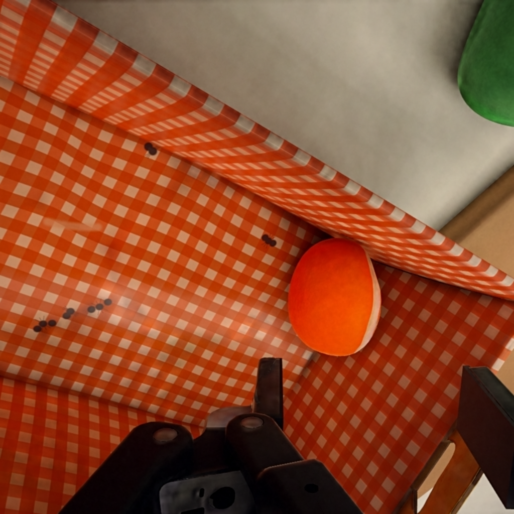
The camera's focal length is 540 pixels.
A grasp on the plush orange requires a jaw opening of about 4.3 cm.
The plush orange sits 23.6 cm from the camera.
